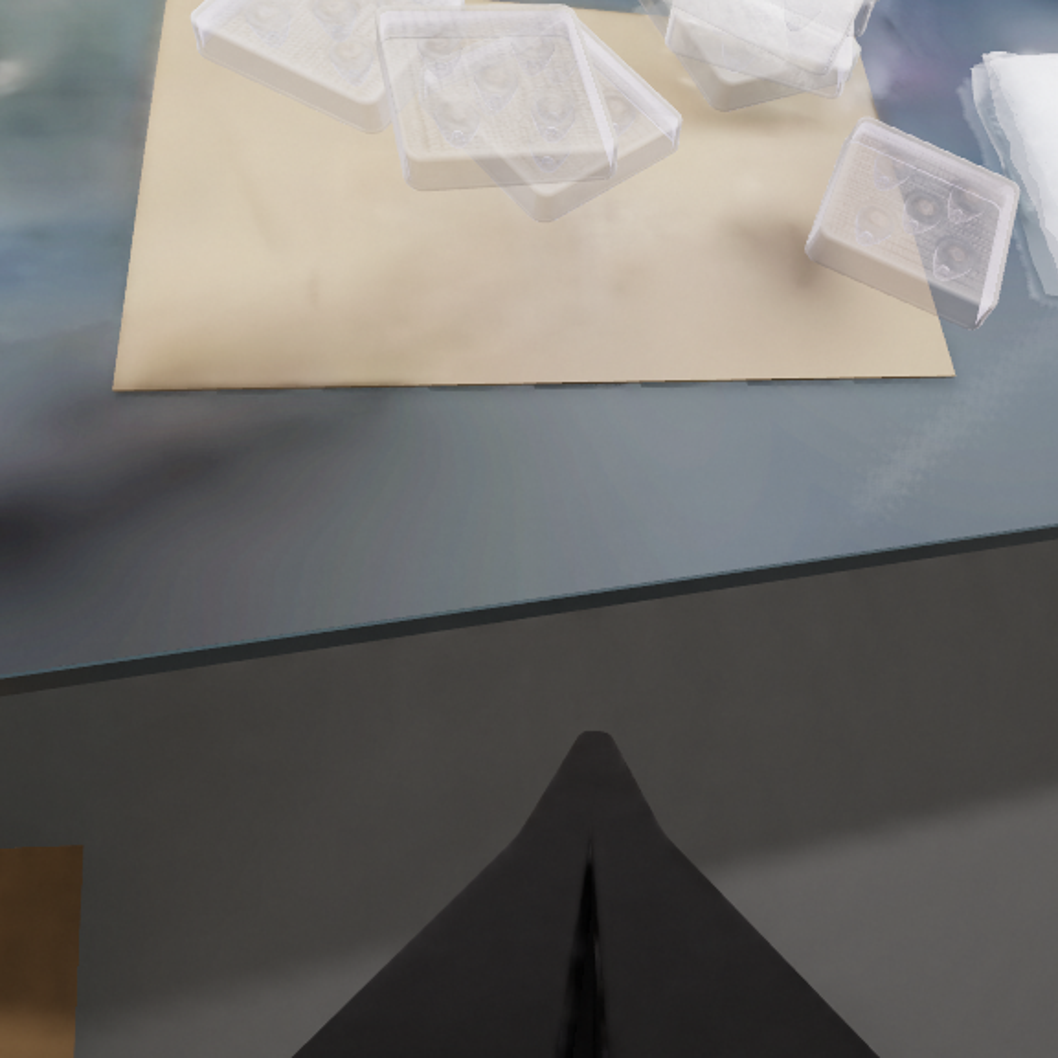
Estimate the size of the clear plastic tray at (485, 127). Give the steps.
Actual size ≈ 10.2 cm
Edges: (387, 100), (600, 86)
Size in the image = √((600 - 387)² + (100 - 86)²) = 213 px
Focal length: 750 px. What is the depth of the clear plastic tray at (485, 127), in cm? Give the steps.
Distance from the camera = focal length × actual size / size in the image = 750 × 10.2 / 213 = 35.9 cm
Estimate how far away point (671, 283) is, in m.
0.373
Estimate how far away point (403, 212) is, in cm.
36.0
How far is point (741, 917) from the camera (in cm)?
6.1
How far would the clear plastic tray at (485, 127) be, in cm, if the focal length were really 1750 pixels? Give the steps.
Distance from the camera = focal length × actual size / size in the image = 1750 × 10.2 / 213 = 83.8 cm
